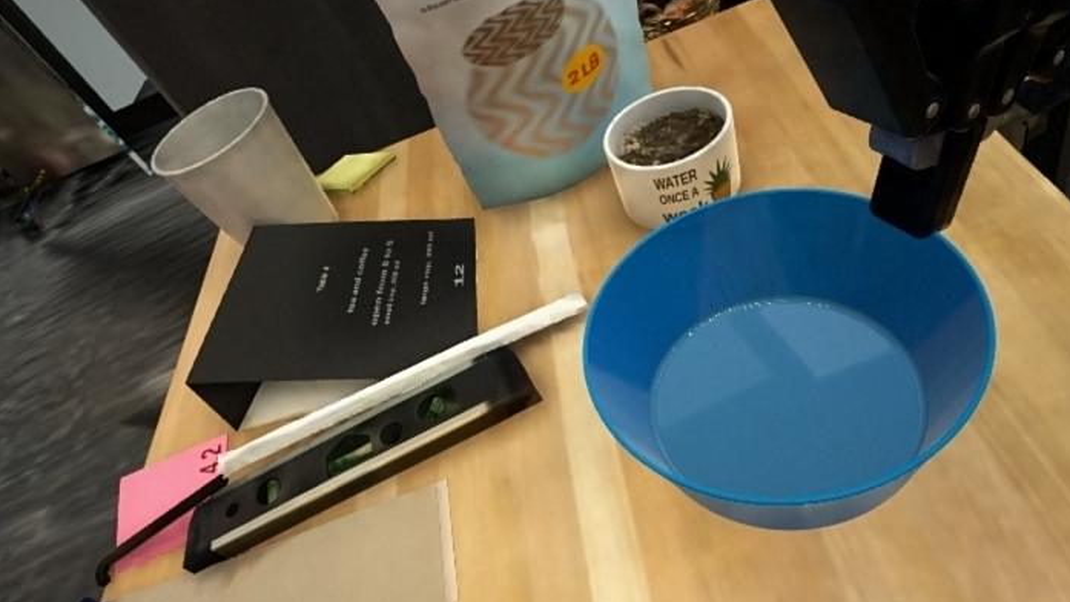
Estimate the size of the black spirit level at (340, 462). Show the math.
Actual size ≈ 22.7 cm
Endpoints: (185, 541), (526, 370)
Size in pixels = √((526 − 185)² + (541 − 370)²) = 381 px
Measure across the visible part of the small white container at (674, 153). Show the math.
Actual size ≈ 7.6 cm
Endpoints: (614, 176), (735, 132)
Size in pixels = √((735 − 614)² + (176 − 132)²) = 129 px
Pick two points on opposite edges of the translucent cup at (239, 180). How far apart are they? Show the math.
Actual size ≈ 8.8 cm
Endpoints: (196, 206), (297, 147)
Size in pixels = √((297 − 196)² + (206 − 147)²) = 117 px
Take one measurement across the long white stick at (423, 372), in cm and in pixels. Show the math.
Actual size ≈ 24.2 cm
Endpoints: (218, 468), (583, 298)
Size in pixels = √((583 − 218)² + (468 − 298)²) = 403 px
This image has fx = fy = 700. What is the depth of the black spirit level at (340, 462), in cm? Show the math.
Distance from the camera = focal length × actual size ÷ size in pixels = 700 × 22.7 ÷ 381 = 41.7 cm
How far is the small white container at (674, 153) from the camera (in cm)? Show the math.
Distance from the camera = focal length × actual size ÷ size in pixels = 700 × 7.6 ÷ 129 = 41.2 cm
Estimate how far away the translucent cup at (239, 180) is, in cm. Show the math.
Distance from the camera = focal length × actual size ÷ size in pixels = 700 × 8.8 ÷ 117 = 52.6 cm
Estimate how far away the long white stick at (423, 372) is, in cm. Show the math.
Distance from the camera = focal length × actual size ÷ size in pixels = 700 × 24.2 ÷ 403 = 42.0 cm
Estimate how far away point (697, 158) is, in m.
0.41
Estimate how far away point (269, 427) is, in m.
0.47
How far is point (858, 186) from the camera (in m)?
0.42
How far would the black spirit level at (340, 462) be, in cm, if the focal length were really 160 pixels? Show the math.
Distance from the camera = focal length × actual size ÷ size in pixels = 160 × 22.7 ÷ 381 = 9.5 cm
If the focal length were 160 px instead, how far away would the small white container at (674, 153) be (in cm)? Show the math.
Distance from the camera = focal length × actual size ÷ size in pixels = 160 × 7.6 ÷ 129 = 9.4 cm
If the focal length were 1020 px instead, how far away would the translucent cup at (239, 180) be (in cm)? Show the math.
Distance from the camera = focal length × actual size ÷ size in pixels = 1020 × 8.8 ÷ 117 = 76.7 cm
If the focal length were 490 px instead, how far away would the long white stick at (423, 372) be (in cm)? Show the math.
Distance from the camera = focal length × actual size ÷ size in pixels = 490 × 24.2 ÷ 403 = 29.4 cm
